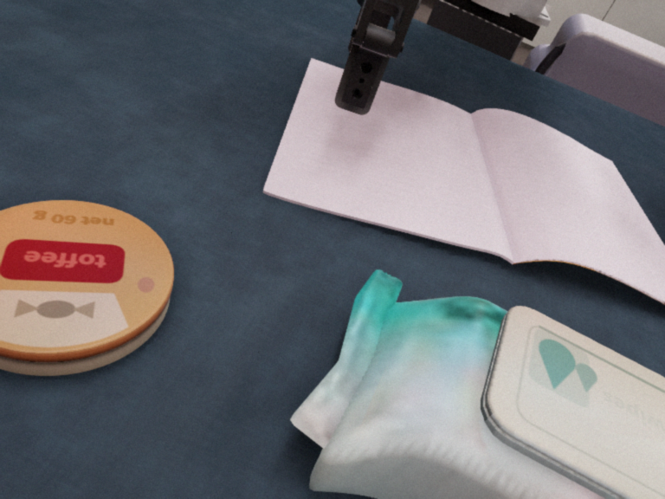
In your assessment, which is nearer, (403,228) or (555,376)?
(555,376)

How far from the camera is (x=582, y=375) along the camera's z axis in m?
0.179

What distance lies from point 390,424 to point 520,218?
0.684 feet

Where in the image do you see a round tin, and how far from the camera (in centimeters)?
(100,297), 18.7 centimeters

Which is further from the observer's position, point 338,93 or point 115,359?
point 338,93

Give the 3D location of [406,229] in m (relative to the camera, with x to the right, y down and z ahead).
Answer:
(0.042, -0.012, 0.291)

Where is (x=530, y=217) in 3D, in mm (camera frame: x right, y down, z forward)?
(125, -20, 324)

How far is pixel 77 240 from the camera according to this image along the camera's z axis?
0.203 metres

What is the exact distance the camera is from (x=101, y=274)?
0.194 meters

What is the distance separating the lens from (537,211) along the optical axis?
12.98 inches

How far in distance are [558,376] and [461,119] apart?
30.8 cm

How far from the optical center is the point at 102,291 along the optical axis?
0.619 feet

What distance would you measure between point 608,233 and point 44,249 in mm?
329

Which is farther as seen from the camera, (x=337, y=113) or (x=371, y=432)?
(x=337, y=113)

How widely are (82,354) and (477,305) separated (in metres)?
0.143

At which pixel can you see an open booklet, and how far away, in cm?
(512, 183), 35.8 cm

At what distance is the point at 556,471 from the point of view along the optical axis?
0.503ft

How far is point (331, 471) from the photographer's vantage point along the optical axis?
0.159 m

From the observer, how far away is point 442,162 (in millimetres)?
364
